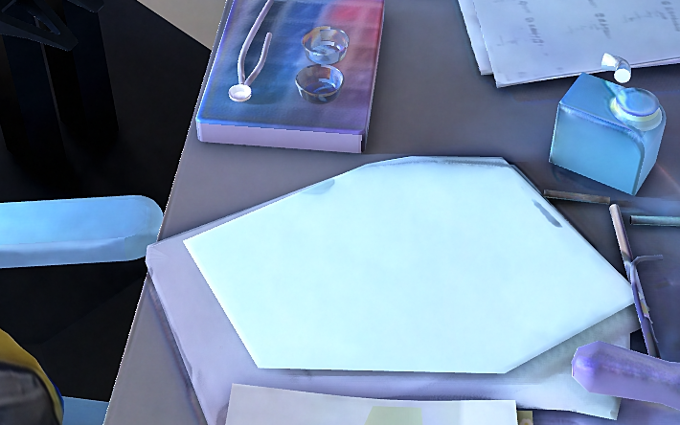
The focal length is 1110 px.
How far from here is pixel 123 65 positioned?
1.823 m

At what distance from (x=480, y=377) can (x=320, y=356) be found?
110 mm

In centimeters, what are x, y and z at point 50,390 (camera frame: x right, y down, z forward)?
(-27.4, 16.8, 107.9)

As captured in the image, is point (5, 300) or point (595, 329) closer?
point (595, 329)

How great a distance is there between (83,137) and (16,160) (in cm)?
10.2

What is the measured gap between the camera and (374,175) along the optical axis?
900 mm

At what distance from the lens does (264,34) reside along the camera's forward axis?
3.306 feet

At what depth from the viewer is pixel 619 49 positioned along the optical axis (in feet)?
3.301

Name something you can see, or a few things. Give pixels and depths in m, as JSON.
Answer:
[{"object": "tweezers", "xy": [238, 91], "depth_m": 0.947}, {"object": "blue cube-shaped container", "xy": [591, 138], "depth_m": 0.876}, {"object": "white paper", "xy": [430, 277], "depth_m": 0.816}]

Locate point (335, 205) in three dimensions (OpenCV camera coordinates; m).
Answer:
(-0.003, -0.006, 0.875)

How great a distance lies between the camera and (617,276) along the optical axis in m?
0.813

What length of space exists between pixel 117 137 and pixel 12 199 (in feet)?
0.605

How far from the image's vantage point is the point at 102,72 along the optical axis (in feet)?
5.324

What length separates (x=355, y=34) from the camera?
1.008 m

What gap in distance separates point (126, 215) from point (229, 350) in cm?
34.4

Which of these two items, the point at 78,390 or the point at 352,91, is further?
the point at 78,390

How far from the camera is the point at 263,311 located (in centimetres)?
79.5
